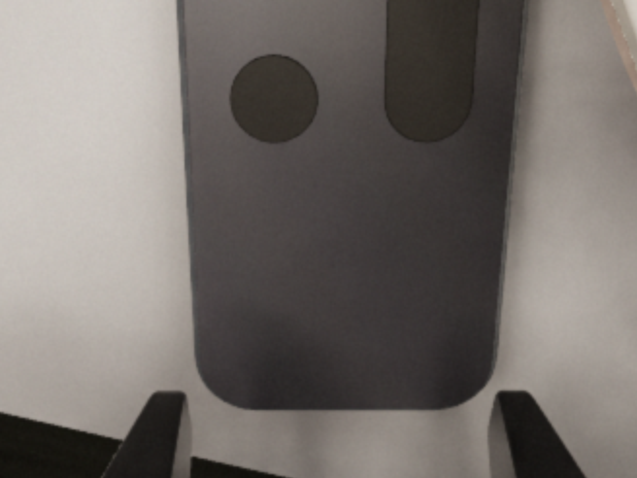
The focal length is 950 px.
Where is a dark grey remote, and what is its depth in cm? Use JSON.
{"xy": [375, 142], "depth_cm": 13.1}
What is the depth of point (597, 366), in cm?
15.5
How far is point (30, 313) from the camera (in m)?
0.152
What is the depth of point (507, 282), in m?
0.149
